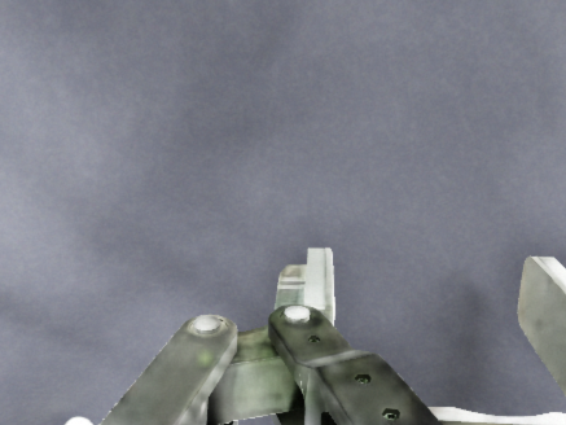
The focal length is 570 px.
<question>What is the depth value of pixel [548, 318]?</question>
<answer>Around 143 millimetres</answer>
<question>Compute the norm of the vector from pixel [395, 26] to pixel [548, 318].</question>
<answer>Around 93 millimetres</answer>
<question>Please report the distance between the lens and pixel [52, 242].</question>
<answer>Around 178 millimetres</answer>
<question>I'd like the distance from the camera to pixel [395, 26].</question>
<answer>Around 170 millimetres</answer>
<question>What is the distance between the camera and pixel [90, 261]?</question>
<answer>Around 184 millimetres</answer>
<question>Compute the depth of pixel [372, 30] in camera coordinates.</question>
<answer>Around 171 millimetres</answer>
<question>What's the depth of pixel [233, 83] in this frame?</question>
<answer>Around 172 millimetres</answer>
